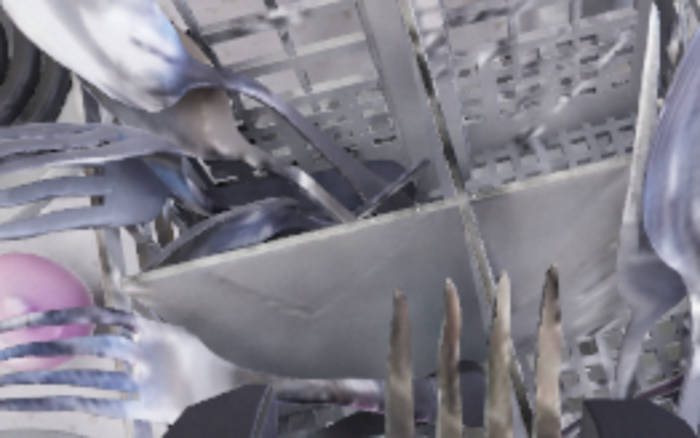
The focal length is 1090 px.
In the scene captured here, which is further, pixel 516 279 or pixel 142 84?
pixel 516 279

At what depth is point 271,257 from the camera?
218 millimetres

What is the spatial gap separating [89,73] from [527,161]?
163 millimetres

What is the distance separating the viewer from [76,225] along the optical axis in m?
0.21

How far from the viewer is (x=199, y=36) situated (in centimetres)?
25.9

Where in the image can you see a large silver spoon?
(124, 62)

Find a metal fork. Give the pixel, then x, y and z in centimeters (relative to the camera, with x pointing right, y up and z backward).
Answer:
(68, 140), at (-4.8, 1.3, -19.2)

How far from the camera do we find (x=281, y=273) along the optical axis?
0.23m

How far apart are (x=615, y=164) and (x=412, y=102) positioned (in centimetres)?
8.7

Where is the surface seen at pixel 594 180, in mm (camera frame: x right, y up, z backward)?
(49, 8, -216)

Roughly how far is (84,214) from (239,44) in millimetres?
168

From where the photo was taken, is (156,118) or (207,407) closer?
(207,407)

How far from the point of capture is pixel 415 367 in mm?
302

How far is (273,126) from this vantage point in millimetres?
301

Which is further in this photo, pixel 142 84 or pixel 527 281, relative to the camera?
pixel 527 281

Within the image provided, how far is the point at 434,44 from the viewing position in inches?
10.50

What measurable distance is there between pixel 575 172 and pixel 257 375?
0.250 feet

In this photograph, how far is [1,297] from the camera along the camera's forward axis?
30.5 cm

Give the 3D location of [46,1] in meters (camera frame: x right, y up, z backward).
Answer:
(-0.058, 0.042, -0.218)
